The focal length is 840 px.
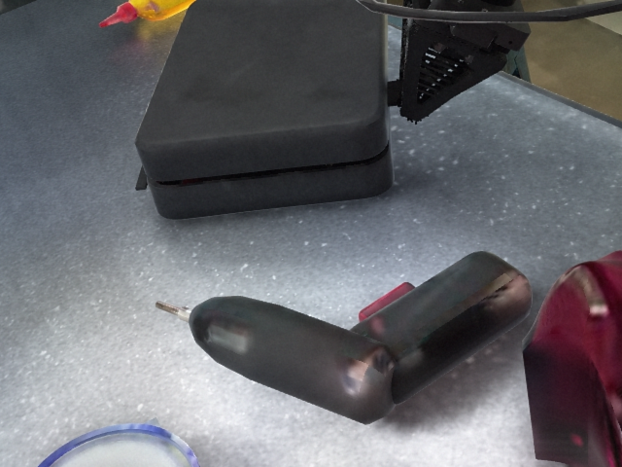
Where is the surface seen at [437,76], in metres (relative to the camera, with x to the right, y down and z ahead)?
(0.085, -0.105, 0.565)

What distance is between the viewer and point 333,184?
57.3cm

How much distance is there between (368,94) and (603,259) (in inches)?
9.08

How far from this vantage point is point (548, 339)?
0.356 meters

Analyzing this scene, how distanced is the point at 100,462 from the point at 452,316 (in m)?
0.191

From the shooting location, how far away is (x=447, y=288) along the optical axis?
0.453m

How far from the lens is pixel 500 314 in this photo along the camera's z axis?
44.6cm

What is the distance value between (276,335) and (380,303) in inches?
2.53

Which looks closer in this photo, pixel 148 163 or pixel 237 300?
pixel 237 300

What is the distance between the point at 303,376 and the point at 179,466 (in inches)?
2.96

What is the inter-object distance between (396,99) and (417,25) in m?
0.074

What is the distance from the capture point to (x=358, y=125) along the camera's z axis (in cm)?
53.9

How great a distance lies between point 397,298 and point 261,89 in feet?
0.669

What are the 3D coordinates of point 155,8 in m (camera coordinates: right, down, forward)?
(-0.159, -0.229, 0.855)

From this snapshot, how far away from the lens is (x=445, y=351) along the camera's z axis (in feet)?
1.419

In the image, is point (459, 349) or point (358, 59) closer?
point (459, 349)

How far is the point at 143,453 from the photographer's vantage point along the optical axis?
0.413 m

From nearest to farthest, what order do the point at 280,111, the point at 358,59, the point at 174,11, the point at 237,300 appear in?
the point at 237,300 → the point at 280,111 → the point at 358,59 → the point at 174,11

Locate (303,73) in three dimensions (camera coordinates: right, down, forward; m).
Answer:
(-0.005, -0.114, 0.599)

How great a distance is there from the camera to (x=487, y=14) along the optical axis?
457mm

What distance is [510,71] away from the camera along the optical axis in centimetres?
128.3

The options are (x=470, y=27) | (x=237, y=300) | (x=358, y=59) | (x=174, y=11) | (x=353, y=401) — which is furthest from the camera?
(x=174, y=11)

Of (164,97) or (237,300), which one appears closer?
(237,300)
